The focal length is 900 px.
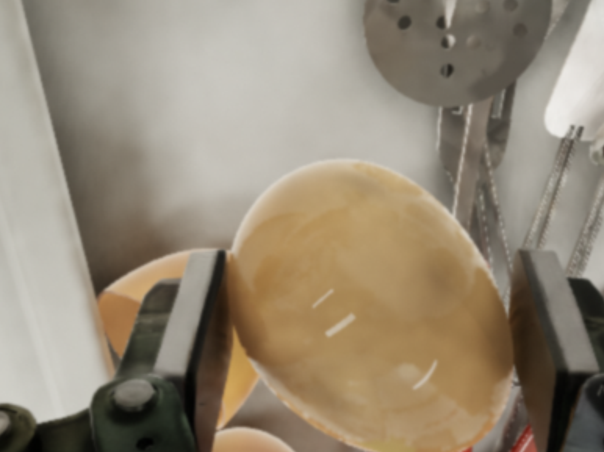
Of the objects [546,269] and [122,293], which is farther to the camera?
[122,293]

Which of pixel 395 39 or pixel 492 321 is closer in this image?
pixel 492 321

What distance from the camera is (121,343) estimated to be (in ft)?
0.78

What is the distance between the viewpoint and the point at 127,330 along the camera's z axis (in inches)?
9.41

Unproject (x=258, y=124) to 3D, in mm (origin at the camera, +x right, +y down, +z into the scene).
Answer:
(-11, -26, 226)

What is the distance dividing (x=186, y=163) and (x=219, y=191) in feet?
0.04

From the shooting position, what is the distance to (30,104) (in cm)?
18.4

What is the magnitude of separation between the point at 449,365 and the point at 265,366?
0.03 m

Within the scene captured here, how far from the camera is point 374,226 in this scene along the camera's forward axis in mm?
144

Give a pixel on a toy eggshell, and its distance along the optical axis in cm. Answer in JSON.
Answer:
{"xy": [329, 268], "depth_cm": 14.2}

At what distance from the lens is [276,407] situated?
0.887ft

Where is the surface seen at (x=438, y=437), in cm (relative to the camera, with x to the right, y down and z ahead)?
(2.4, 3.7, 15.7)

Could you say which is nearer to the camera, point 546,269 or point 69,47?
point 546,269

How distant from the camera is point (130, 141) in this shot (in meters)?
0.22

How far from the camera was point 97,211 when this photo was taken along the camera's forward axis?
231 mm

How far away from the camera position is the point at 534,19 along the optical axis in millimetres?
214

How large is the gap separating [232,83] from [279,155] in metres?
0.02

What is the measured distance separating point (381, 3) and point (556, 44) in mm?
51
